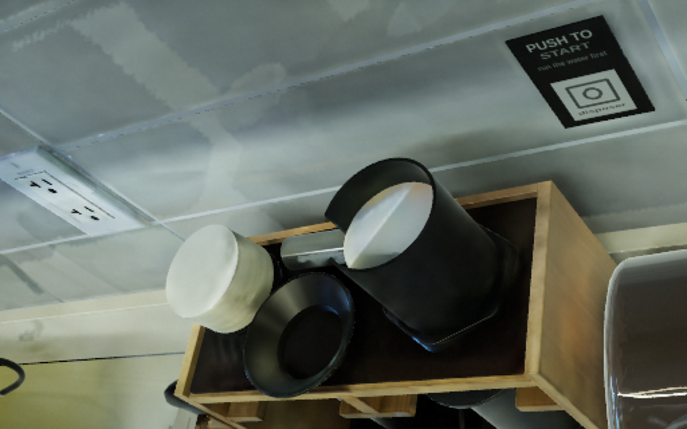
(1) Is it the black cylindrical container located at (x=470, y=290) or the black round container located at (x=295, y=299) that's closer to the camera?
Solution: the black cylindrical container
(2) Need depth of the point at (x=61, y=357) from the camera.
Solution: 99.6 cm
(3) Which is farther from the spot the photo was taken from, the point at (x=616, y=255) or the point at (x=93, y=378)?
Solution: the point at (x=93, y=378)
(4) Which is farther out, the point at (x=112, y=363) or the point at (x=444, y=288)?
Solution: the point at (x=112, y=363)
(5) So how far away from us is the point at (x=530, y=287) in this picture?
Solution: 46.5 cm
